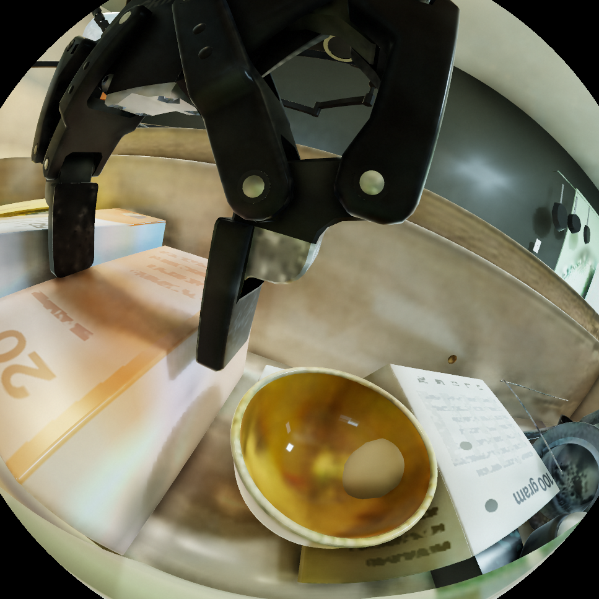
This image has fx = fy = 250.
I need to know if the golden-brown bowl at column 282, row 470 is closer than 20 cm to the camera.
Yes
does point column 477, row 350 sit further than 8.2 cm away from the lens
Yes
How far is point column 93, row 215 from me, looking through this camera, in cm?
7
